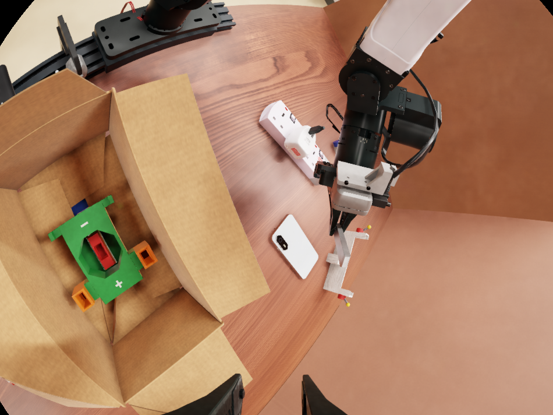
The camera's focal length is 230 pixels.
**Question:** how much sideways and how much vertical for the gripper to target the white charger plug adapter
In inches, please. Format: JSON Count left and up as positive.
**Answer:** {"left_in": -1.0, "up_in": 8.3}

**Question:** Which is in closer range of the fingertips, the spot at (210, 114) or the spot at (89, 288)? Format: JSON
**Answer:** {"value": "spot at (89, 288)"}

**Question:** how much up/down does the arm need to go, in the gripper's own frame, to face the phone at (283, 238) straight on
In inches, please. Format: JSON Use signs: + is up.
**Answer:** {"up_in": 1.2}

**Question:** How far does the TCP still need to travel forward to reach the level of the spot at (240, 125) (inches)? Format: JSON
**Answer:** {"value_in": 11.5}

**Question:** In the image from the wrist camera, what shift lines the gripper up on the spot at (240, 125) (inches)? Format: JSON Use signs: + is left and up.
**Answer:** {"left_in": 2.9, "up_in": 9.3}

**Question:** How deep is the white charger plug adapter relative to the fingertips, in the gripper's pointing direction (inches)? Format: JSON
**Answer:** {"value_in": 12.0}

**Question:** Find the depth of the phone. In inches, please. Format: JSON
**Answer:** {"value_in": 17.9}

